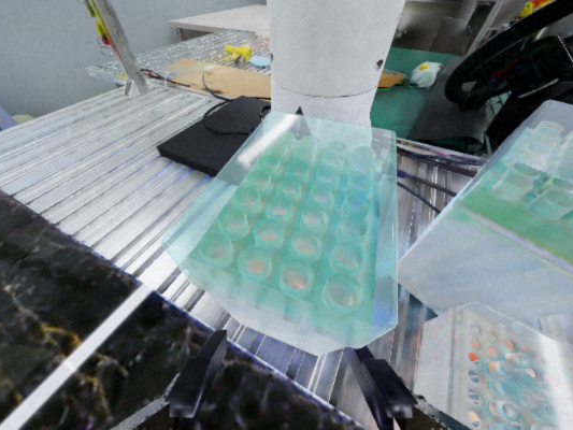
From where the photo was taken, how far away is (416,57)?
94.9cm

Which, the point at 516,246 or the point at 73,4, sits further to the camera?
the point at 73,4

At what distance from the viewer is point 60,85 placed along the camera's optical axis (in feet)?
3.808

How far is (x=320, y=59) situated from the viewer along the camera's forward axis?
0.156 meters

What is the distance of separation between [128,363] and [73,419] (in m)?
0.044

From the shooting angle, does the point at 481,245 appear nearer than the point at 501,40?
Yes

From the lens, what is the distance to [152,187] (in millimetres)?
319

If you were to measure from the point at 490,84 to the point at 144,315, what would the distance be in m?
0.780

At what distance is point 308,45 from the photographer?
5.97 inches

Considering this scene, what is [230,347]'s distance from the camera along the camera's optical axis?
0.611ft

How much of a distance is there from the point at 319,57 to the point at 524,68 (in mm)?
549

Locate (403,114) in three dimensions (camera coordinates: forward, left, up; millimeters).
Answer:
(583, -330, 287)

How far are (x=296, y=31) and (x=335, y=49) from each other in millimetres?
32

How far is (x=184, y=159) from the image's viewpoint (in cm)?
34.4

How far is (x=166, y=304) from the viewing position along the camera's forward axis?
20.8 cm

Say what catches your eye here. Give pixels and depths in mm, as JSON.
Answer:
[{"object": "white bag", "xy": [435, 69], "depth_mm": 719}]

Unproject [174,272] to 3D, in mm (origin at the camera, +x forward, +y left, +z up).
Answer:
(238, 136, -69)

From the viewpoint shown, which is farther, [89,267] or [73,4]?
[73,4]
